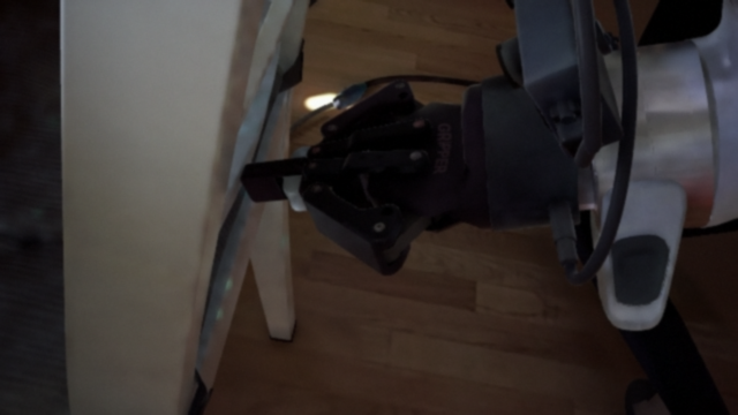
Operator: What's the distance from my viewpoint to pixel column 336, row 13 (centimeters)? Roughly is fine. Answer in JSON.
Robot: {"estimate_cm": 144}
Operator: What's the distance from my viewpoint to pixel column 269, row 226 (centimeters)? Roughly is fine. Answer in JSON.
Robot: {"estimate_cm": 70}
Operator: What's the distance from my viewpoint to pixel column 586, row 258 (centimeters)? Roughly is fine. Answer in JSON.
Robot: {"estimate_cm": 87}
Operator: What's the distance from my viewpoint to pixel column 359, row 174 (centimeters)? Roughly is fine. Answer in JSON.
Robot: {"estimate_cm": 32}
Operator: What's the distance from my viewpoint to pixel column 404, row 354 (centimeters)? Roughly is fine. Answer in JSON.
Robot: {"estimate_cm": 89}
